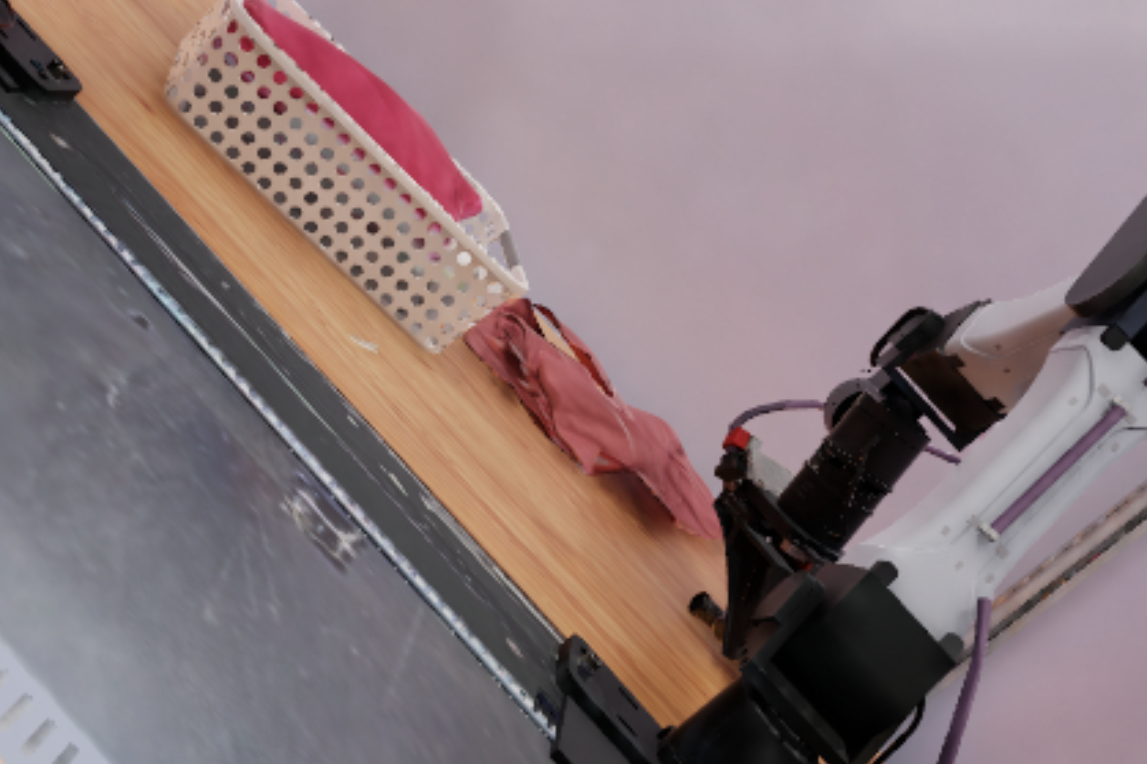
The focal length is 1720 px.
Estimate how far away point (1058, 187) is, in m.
1.61
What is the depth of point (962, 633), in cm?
90.3
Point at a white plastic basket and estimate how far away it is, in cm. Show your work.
Location: (173, 99)
Endpoints: (198, 22), (488, 312)
Size in pixels = √((488 - 198)² + (312 - 22)²) = 410 px
Physical size ≈ 29.3 cm
Distance from the camera = focal length · physical size / size in pixels = 1720 · 29.3 / 410 = 122.9 cm
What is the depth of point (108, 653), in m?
0.57
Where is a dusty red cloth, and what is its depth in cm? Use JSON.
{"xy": [595, 442], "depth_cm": 131.6}
